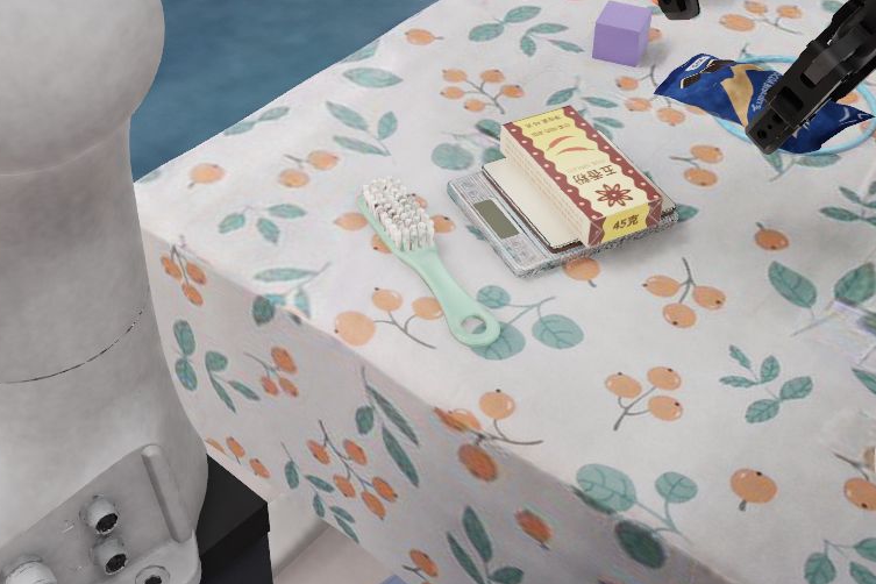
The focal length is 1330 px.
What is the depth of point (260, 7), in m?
1.13
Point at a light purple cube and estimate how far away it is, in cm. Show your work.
Position in the image: (618, 22)
Opposite edges: (615, 62), (628, 3)
Apparent size = √((628 - 615)² + (62 - 3)²) = 60 px
Real size ≈ 5.0 cm
Depth = focal length × real size / apparent size = 1330 × 5.0 / 60 = 110.8 cm
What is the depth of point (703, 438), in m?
0.76
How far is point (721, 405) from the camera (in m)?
0.78
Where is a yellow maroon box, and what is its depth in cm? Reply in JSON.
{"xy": [543, 149], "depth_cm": 91.0}
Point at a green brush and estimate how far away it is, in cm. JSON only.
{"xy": [417, 249], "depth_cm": 87.7}
